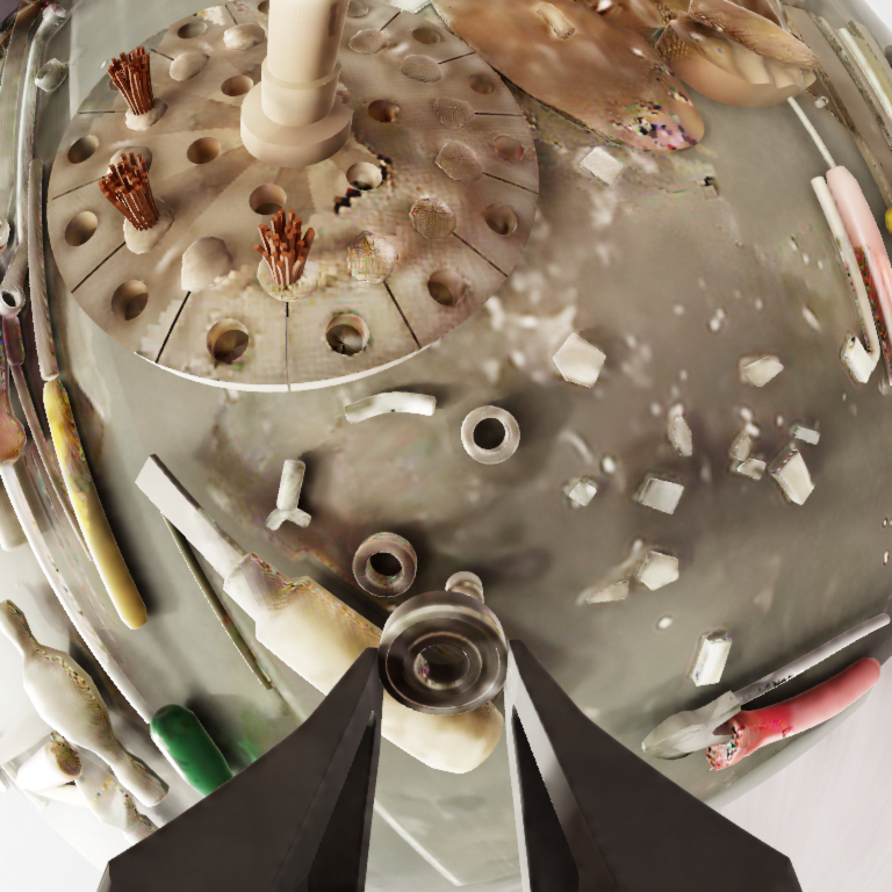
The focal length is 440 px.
Viewed through the wrist-mounted camera, the small curved cylinder at (385, 402) is displaced vertically from the gripper's boresight by 5 centimeters up.
The along-axis distance from the fingertips to the small curved cylinder at (385, 402) works out to 5 centimeters.
Measured against the beige wooden handled chisel at (301, 626) and the red handled pliers at (819, 704), the gripper tips sit closer to the beige wooden handled chisel.
Measured against the claw, the small curved cylinder at (385, 402) lies left.
